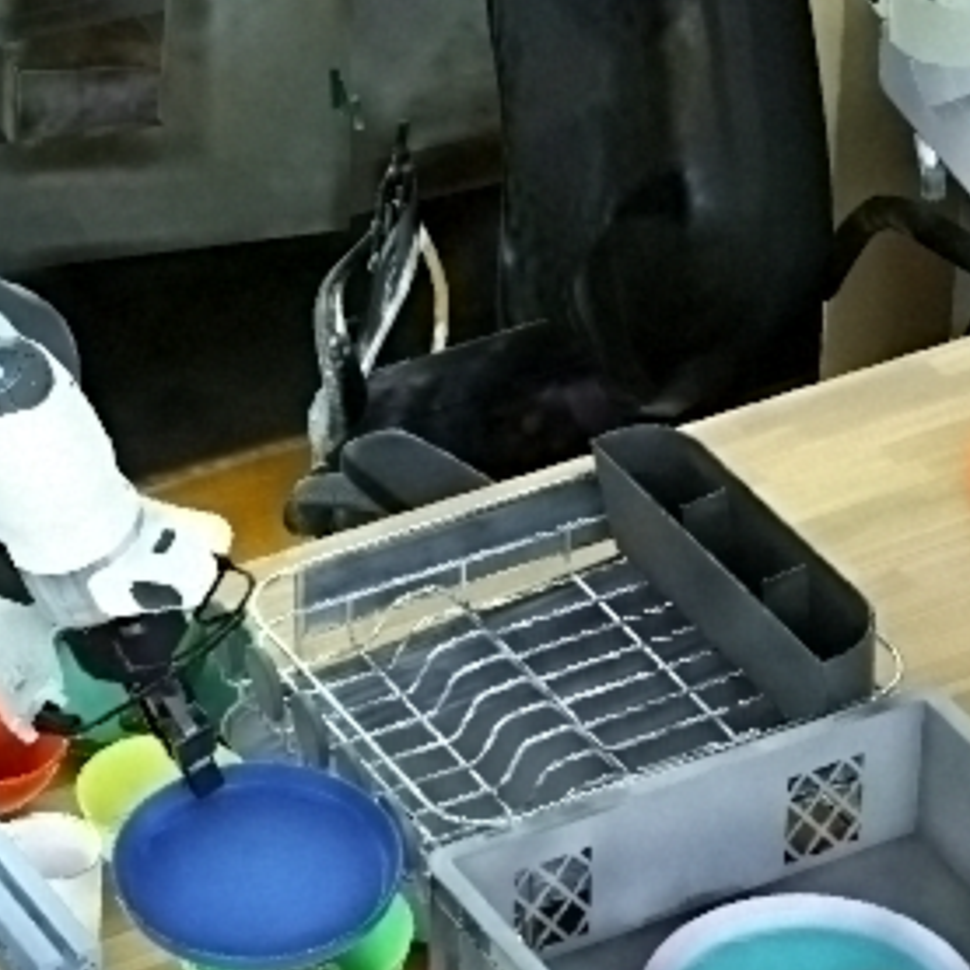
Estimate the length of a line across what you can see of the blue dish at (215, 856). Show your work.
Real span: about 18.6 cm
Edges: (108, 866), (401, 866)
Apparent span = 401 - 108 = 293 px
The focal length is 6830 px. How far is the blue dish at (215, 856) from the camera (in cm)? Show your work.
Depth = focal length * real span / apparent span = 6830 * 18.6 / 293 = 433.6 cm
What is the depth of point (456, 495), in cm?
510.4
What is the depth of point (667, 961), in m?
4.45
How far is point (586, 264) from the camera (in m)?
5.37
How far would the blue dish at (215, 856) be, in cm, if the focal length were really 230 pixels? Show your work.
Depth = focal length * real span / apparent span = 230 * 18.6 / 293 = 14.6 cm
